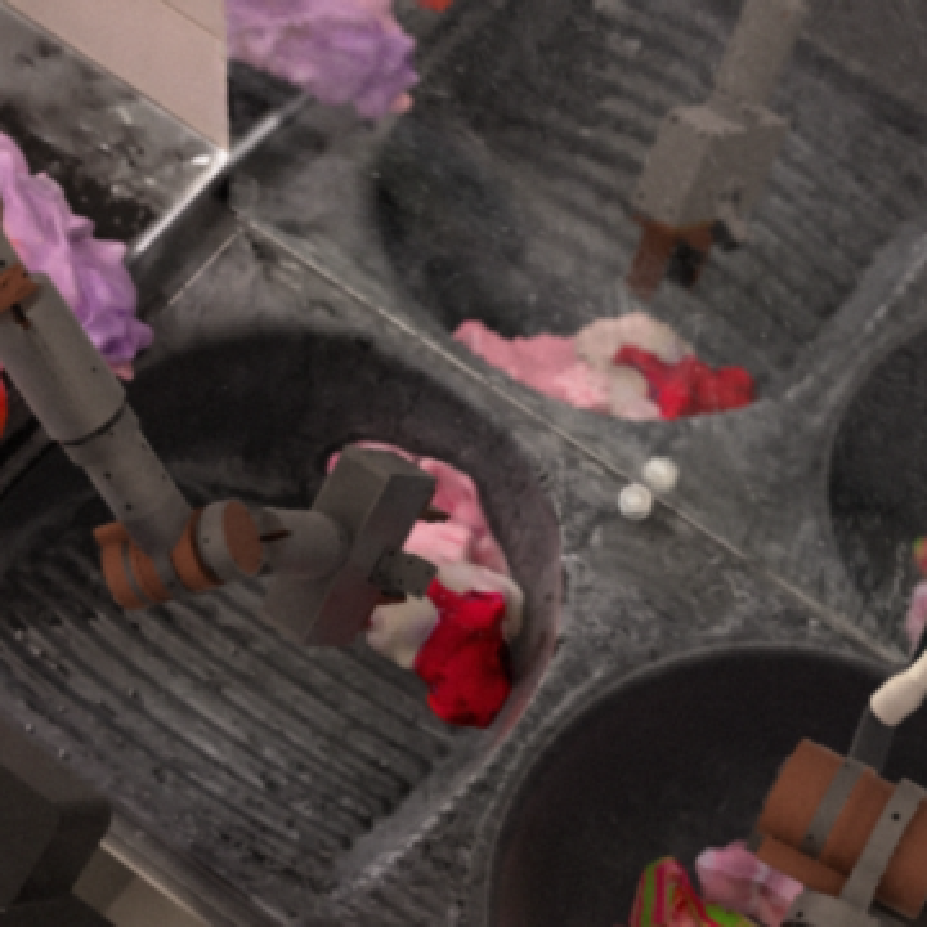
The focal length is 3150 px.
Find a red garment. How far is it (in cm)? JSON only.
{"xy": [469, 670], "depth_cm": 249.2}
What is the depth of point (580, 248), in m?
2.283
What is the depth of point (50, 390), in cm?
205.9
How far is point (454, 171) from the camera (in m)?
2.322
